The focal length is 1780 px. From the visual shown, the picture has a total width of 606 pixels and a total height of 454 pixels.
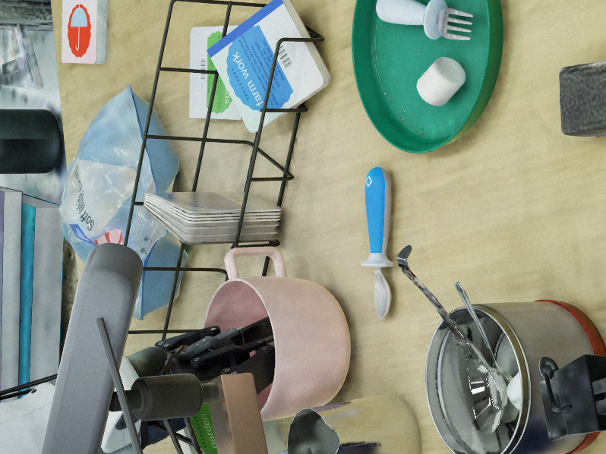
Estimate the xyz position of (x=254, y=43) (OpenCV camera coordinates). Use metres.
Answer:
(-0.044, -0.164, 1.588)

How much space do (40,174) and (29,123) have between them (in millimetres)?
97

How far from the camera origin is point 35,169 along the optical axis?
2.154 m

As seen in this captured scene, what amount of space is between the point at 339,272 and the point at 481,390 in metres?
0.274

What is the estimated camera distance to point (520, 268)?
4.438ft

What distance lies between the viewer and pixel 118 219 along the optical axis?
1772 millimetres

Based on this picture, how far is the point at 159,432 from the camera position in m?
1.462

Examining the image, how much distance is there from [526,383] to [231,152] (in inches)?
22.38

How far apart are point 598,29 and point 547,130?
0.092 metres

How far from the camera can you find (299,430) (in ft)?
4.871

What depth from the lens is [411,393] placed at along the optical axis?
147.6 cm

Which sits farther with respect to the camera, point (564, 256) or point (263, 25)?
point (263, 25)

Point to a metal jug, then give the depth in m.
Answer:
(378, 438), 1.440 m

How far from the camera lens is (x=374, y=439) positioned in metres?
1.438

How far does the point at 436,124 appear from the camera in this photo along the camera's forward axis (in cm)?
142.9

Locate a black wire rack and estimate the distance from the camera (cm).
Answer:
[253, 159], 157.6 cm

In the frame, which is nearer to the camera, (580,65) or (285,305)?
(580,65)

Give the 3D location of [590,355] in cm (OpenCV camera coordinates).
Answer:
(17.9, 8.0, 110.5)

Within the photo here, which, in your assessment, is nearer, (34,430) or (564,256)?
(564,256)
